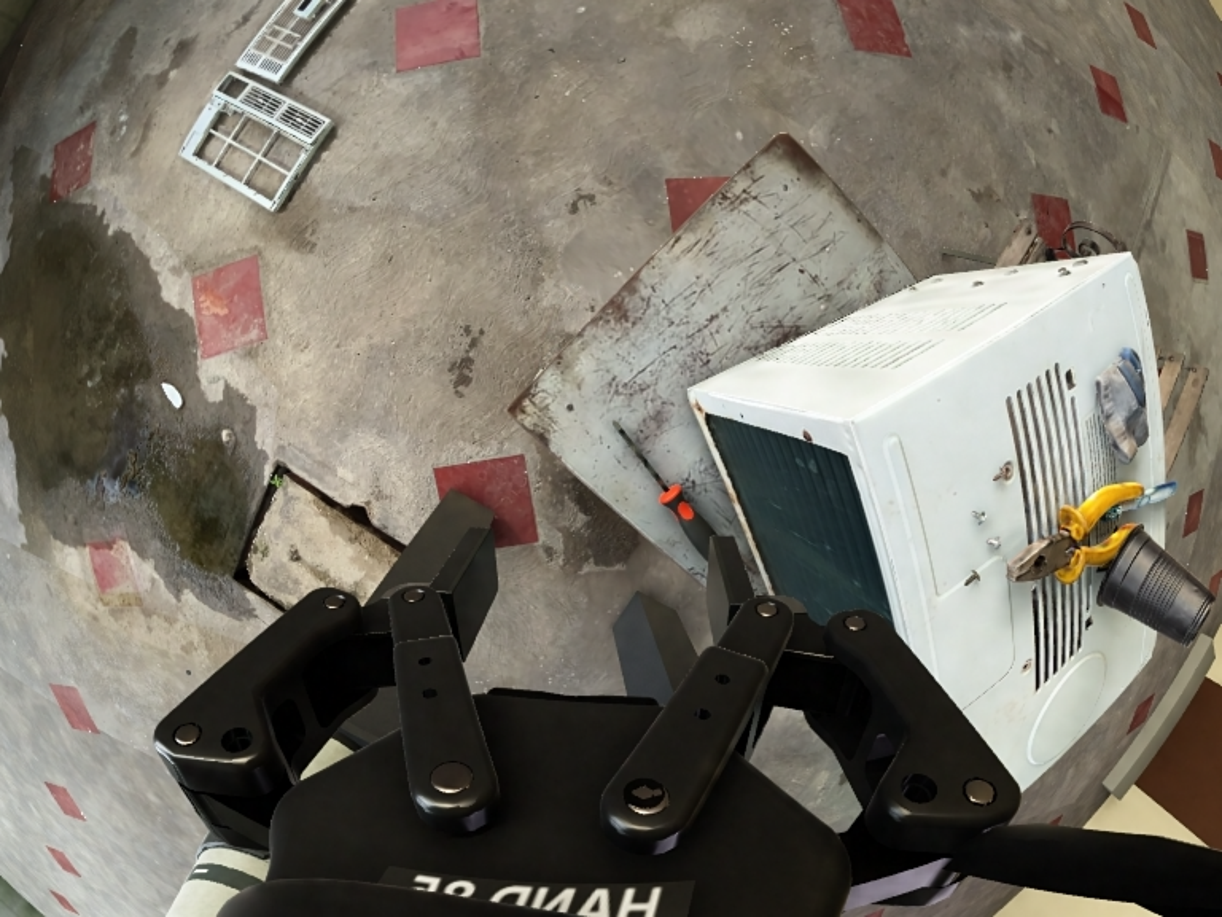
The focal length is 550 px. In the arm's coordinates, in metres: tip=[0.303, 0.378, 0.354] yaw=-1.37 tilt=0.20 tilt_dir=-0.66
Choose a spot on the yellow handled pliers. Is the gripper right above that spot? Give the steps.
Yellow handled pliers: at (1063, 548)
Going straight down, the gripper lands at: (568, 412)
Error right in the picture: about 0.324 m
Error up in the picture: about -0.050 m
Picture right, in the arm's axes = (cos(yaw), sin(yaw)) = (cos(-1.37), sin(-1.37)) = (0.199, -0.980)
Picture up, in the arm's axes = (-sin(yaw), cos(yaw)) = (0.980, 0.199)
Move = error right * picture right + error up * picture up = 0.324 * (0.199, -0.980) + (-0.050) * (0.980, 0.199) = (0.015, -0.327) m
Target = tip + move = (0.303, 0.378) + (0.015, -0.327) = (0.318, 0.051) m
Distance to move = sqrt(0.015^2 + (-0.327)^2) = 0.327 m
Lined up (within 0.02 m)? 0.327 >= 0.02, so no
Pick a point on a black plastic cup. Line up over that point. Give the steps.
Black plastic cup: at (1146, 567)
Going straight down, the gripper lands at: (568, 412)
Error right in the picture: about 0.426 m
Error up in the picture: about -0.068 m
Picture right, in the arm's axes = (cos(yaw), sin(yaw)) = (cos(-1.37), sin(-1.37)) = (0.199, -0.980)
Picture up, in the arm's axes = (-sin(yaw), cos(yaw)) = (0.980, 0.199)
Move = error right * picture right + error up * picture up = 0.426 * (0.199, -0.980) + (-0.068) * (0.980, 0.199) = (0.018, -0.431) m
Target = tip + move = (0.303, 0.378) + (0.018, -0.431) = (0.321, -0.053) m
Distance to move = sqrt(0.018^2 + (-0.431)^2) = 0.431 m
Already lined up (within 0.02 m)? 0.431 >= 0.02, so no
